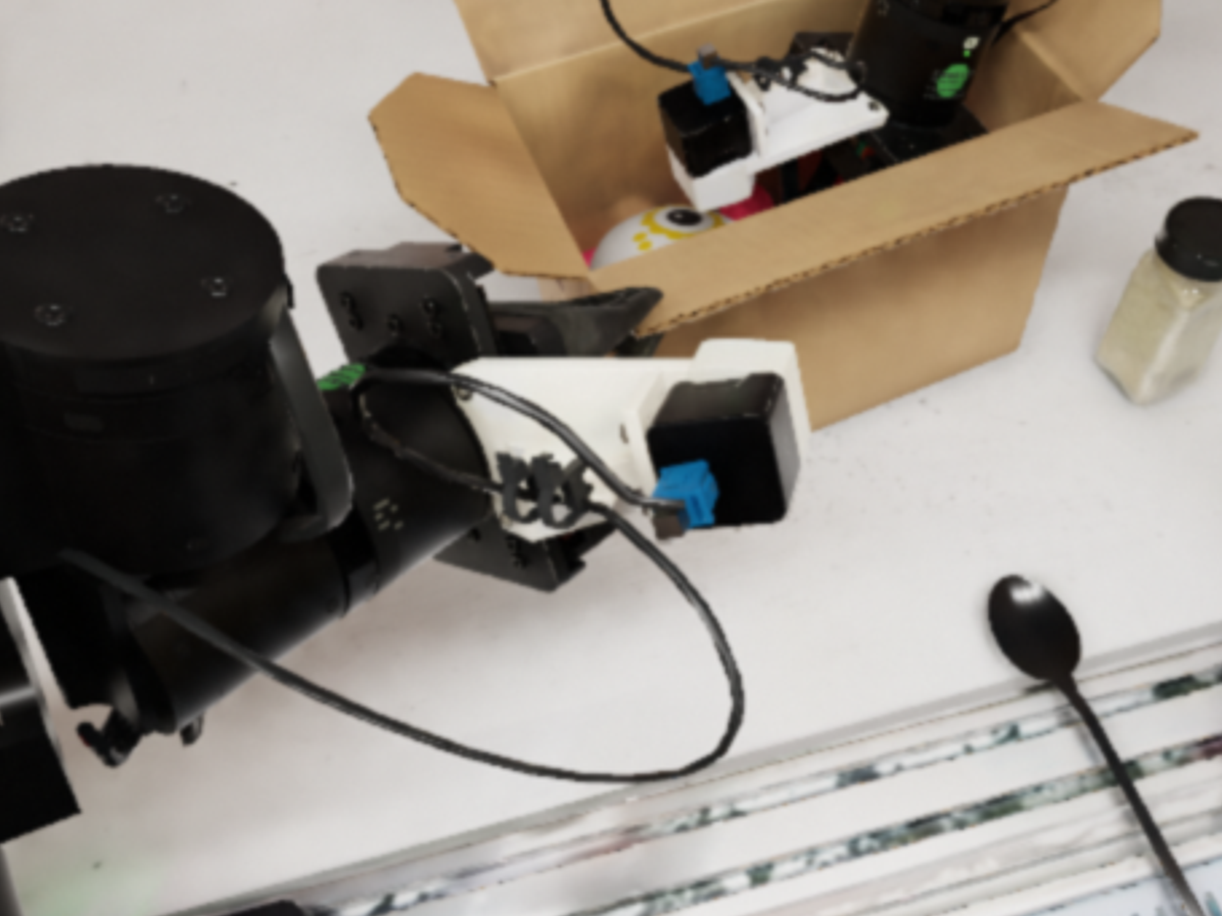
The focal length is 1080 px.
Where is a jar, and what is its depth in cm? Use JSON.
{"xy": [1142, 337], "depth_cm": 54.4}
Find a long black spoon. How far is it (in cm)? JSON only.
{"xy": [1024, 619], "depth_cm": 50.9}
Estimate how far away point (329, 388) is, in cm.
28.2
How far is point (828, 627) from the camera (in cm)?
51.2
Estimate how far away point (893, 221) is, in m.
0.40
